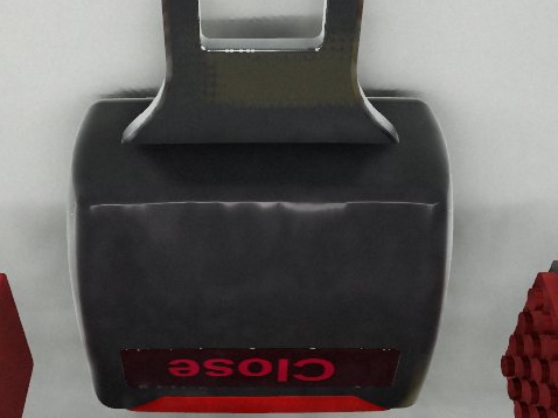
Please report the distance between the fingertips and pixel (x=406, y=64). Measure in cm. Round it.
4 cm
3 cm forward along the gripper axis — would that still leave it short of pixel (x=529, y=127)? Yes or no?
No
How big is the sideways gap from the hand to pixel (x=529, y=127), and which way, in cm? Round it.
Right 4 cm
